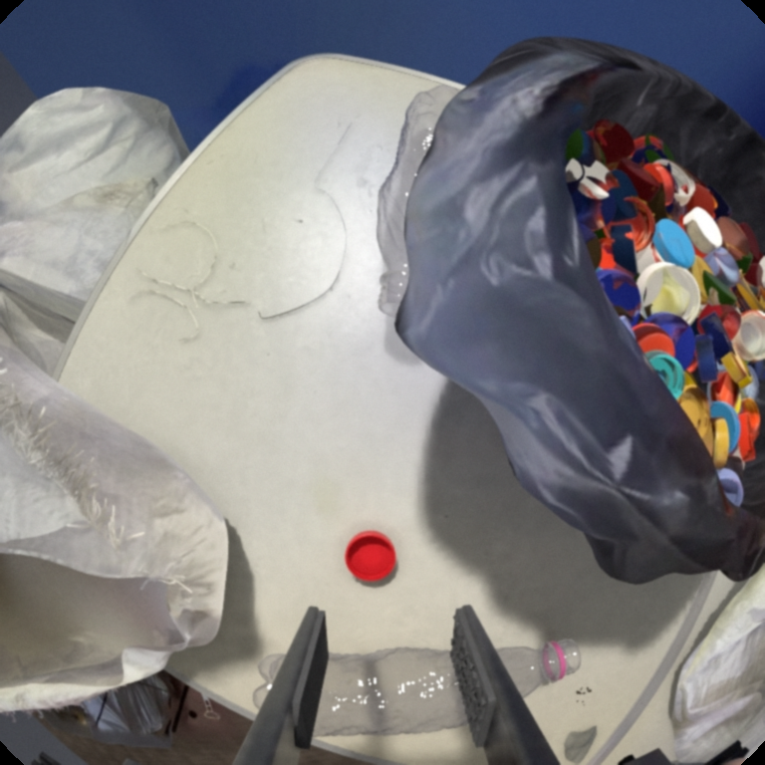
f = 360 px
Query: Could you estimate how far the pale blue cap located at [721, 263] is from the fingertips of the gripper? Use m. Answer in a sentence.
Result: The pale blue cap located at [721, 263] is located 0.257m from the end effector's fingertips.
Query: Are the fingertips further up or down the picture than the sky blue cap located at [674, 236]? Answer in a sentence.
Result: The fingertips are further down in the picture.
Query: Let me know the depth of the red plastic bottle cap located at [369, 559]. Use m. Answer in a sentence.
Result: Along the camera's viewing axis, the red plastic bottle cap located at [369, 559] is 0.205m out.
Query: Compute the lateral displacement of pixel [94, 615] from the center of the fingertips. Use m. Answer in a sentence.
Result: The lateral offset of pixel [94, 615] from the gripper fingertips is 0.234m to the left.
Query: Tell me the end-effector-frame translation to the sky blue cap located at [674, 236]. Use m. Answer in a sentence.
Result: Reaching the sky blue cap located at [674, 236] means the fingers travel 0.153m to the right, 0.174m up and 0.018m forward.
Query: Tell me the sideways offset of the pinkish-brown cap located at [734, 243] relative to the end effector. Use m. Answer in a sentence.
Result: I need to move sideways to line up with the pinkish-brown cap located at [734, 243], and the move is 0.216m to the right.
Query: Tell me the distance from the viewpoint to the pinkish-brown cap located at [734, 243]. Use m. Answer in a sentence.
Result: The range from the camera to the pinkish-brown cap located at [734, 243] is 0.136m.
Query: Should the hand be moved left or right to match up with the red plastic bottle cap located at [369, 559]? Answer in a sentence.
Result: Horizontally, the red plastic bottle cap located at [369, 559] is offset from the gripper to the left.
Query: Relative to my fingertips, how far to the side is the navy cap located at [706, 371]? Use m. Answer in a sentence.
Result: The side-to-side move that centers the gripper on the navy cap located at [706, 371] is 0.165m to the right.
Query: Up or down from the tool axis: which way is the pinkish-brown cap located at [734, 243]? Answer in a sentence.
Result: To aim directly at the pinkish-brown cap located at [734, 243], the end effector must shift, in its own frame, up.
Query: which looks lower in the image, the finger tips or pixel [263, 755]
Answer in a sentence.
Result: In the image, pixel [263, 755] appears lower than the finger tips.
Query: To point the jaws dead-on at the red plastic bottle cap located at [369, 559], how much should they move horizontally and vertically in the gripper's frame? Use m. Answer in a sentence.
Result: To center the red plastic bottle cap located at [369, 559] on the tool axis, the gripper moves 0.011m to the left and 0.011m down.
